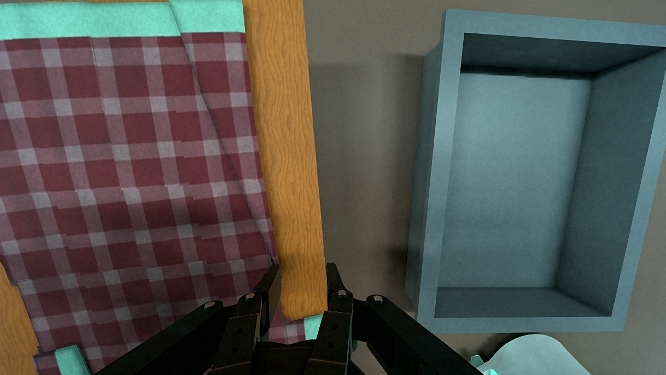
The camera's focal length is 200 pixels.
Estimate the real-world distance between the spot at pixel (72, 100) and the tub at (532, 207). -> 22.5 inches
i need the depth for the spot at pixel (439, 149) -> 9.3 inches
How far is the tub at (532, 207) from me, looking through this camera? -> 12.8 inches
